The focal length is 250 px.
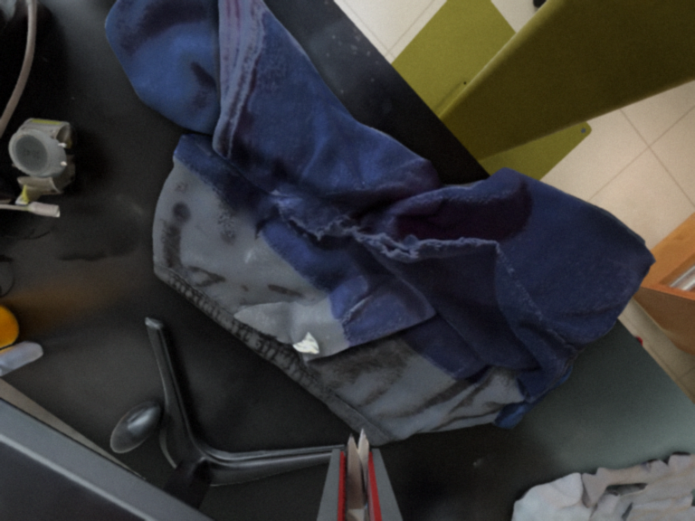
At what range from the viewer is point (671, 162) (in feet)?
3.120

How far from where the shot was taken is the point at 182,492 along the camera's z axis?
264mm

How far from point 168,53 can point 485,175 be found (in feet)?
0.984

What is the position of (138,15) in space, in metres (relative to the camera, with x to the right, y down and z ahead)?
(-0.168, -0.196, 0.203)

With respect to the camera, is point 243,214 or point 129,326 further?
point 129,326

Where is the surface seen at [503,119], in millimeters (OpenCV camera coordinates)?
(255, -230, 413)

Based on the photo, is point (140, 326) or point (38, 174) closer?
point (38, 174)

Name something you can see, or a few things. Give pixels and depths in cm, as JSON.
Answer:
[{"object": "round grey-white disc", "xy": [32, 153], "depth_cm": 21.9}]

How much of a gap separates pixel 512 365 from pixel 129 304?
0.415 metres

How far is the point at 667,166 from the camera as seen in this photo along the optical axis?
954 mm

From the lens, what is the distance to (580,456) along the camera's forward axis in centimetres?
31.1

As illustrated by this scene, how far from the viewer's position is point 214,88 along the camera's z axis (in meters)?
0.214

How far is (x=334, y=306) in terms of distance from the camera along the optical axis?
246 millimetres

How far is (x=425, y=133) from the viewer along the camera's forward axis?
0.796ft

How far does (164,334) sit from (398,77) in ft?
1.173

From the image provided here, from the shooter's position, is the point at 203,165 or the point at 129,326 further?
the point at 129,326

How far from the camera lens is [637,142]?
93.9 cm

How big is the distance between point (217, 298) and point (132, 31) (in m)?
0.237
